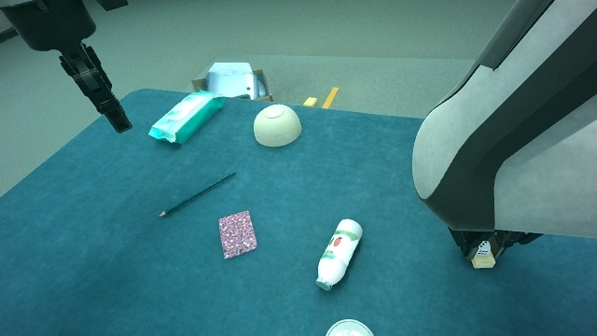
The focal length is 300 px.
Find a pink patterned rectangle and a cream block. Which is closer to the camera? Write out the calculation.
Pink patterned rectangle: at (229, 227), depth: about 53.8 cm
Cream block: at (479, 261), depth: about 42.4 cm
Compare the depths: 42.4 < 53.8
Closer to the camera: cream block
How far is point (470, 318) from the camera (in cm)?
38.9
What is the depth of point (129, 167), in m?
0.697
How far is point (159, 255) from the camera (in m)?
0.518
